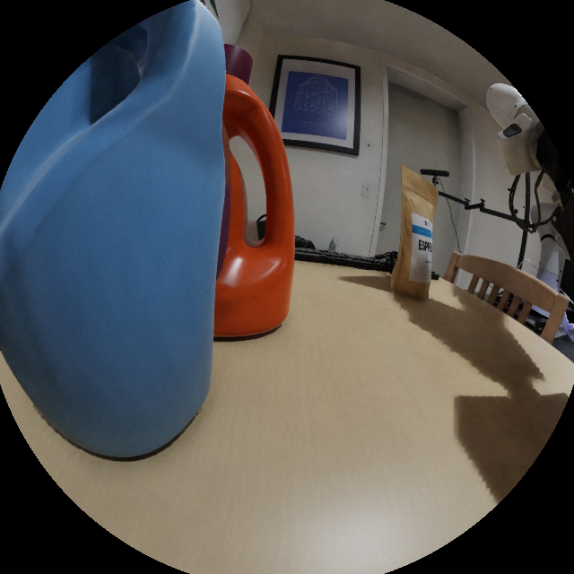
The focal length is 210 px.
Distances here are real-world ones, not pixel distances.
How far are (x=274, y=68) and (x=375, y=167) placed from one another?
3.619 ft

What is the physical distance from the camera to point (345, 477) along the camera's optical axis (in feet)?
0.207

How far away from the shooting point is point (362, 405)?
4.21 inches

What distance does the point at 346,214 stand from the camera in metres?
1.335

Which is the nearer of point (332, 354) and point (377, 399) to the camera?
point (377, 399)

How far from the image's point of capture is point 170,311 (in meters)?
0.049

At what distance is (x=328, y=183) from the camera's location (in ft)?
4.161

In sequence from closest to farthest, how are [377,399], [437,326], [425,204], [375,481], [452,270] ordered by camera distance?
[375,481] → [377,399] → [437,326] → [425,204] → [452,270]

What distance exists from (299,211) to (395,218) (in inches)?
36.58

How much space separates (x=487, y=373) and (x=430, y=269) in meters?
0.237

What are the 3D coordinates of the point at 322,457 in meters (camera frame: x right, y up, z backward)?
(0.017, -0.080, -0.074)

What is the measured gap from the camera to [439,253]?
1578 mm

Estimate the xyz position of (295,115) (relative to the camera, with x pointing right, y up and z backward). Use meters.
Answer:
(0.058, 1.173, -1.088)

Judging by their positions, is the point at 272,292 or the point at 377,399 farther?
the point at 272,292

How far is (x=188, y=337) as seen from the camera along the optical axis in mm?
61

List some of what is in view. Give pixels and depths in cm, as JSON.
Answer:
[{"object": "black keyboard", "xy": [364, 264], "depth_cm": 48.4}, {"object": "wooden chair", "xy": [500, 277], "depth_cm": 36.9}, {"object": "brown coffee bag", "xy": [421, 198], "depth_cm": 31.0}]

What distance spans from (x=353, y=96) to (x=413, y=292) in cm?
158.0

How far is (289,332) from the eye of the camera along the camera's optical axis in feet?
0.604
